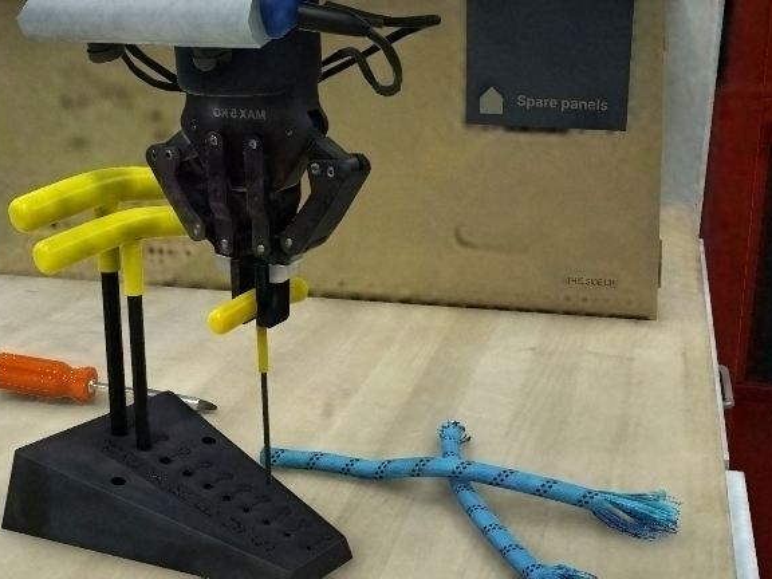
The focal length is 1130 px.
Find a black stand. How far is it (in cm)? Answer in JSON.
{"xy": [101, 489], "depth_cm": 66.5}
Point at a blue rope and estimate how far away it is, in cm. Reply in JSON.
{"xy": [513, 554], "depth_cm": 63.8}
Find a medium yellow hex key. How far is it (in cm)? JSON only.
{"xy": [60, 252], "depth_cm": 63.0}
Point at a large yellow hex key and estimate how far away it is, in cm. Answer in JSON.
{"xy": [113, 182], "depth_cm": 67.4}
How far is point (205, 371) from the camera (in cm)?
96.0
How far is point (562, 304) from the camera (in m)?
1.105
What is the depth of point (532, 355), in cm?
99.3
